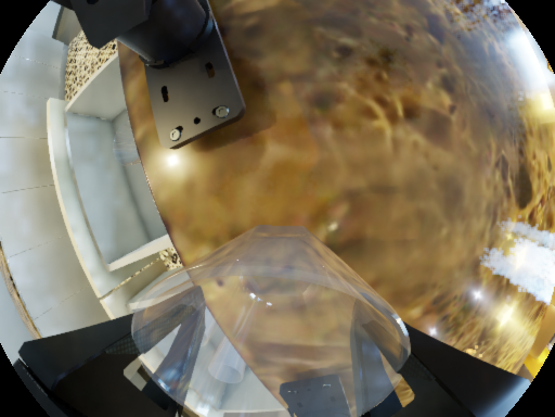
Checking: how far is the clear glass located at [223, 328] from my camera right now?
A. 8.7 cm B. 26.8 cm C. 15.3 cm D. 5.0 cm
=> A
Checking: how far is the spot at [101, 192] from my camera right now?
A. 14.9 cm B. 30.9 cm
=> B
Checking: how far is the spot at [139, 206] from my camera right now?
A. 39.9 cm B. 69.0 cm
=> A
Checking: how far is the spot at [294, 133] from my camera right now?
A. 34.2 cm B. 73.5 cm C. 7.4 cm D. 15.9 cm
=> D
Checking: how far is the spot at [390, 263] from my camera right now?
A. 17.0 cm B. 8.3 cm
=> A
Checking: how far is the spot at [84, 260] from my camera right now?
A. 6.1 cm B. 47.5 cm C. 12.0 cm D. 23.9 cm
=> D
